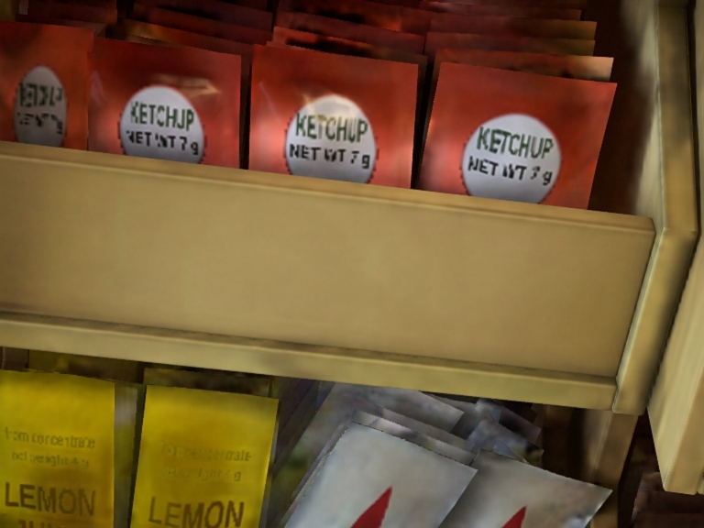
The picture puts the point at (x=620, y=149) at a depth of 353mm.
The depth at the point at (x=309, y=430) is 394mm.
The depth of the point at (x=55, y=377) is 365mm.
